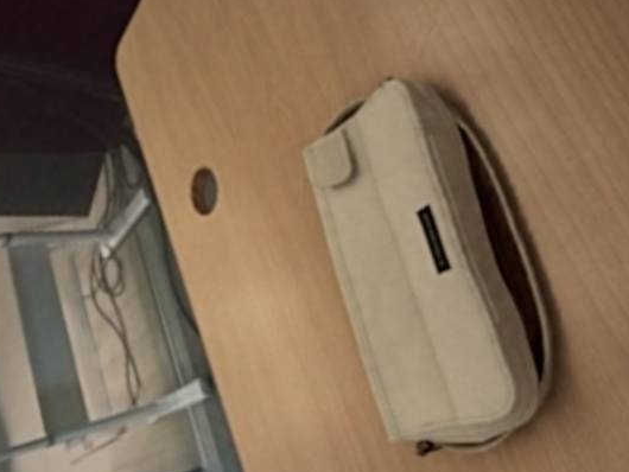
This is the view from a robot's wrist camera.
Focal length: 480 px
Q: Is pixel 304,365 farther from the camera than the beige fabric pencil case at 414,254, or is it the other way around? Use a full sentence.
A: Between the beige fabric pencil case at 414,254 and pixel 304,365, the one that lies farther from the camera is pixel 304,365.
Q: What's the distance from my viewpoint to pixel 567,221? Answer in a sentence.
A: The distance from the camera to pixel 567,221 comes out to 0.257 meters.
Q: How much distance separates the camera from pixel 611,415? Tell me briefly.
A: The range from the camera to pixel 611,415 is 0.242 meters.
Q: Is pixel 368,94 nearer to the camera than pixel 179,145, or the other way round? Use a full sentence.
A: Measured from the camera, the closer of pixel 179,145 and pixel 368,94 is pixel 368,94.
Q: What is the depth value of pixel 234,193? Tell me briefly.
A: The range from the camera to pixel 234,193 is 0.471 meters.
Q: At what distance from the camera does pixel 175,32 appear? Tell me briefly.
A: The range from the camera to pixel 175,32 is 0.535 meters.
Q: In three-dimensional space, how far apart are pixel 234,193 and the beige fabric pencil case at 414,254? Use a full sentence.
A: The direct distance between pixel 234,193 and the beige fabric pencil case at 414,254 works out to 0.239 meters.
